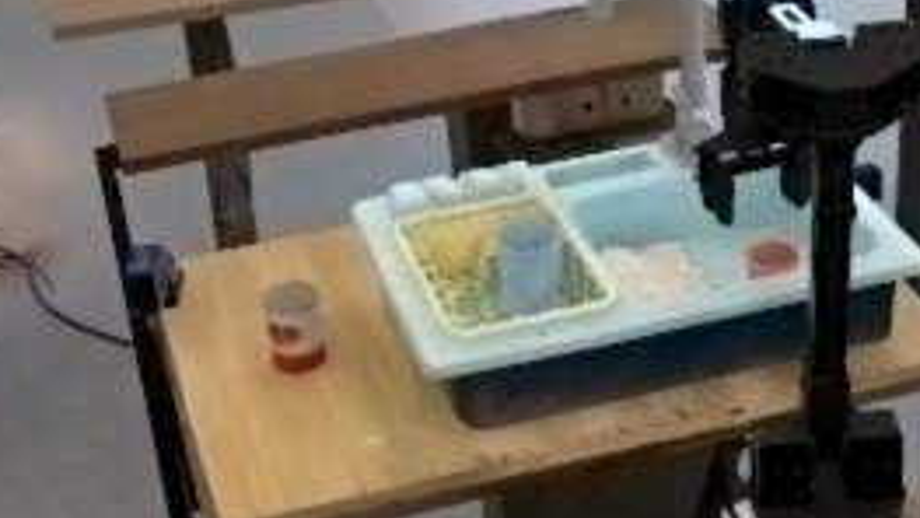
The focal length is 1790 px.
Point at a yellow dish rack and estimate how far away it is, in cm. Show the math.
Location: (460, 246)
Edge pixels: (417, 282), (586, 248)
Size in pixels = √((586 − 417)² + (282 − 248)²) = 172 px
Actual size ≈ 13.4 cm
Depth = focal length × actual size / size in pixels = 1790 × 13.4 / 172 = 139.5 cm
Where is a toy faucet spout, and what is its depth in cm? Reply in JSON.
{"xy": [701, 127], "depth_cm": 148.0}
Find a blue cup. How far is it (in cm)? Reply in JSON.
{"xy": [533, 250], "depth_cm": 139.7}
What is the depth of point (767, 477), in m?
1.130
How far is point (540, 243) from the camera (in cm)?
139.1
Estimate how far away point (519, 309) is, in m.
1.378
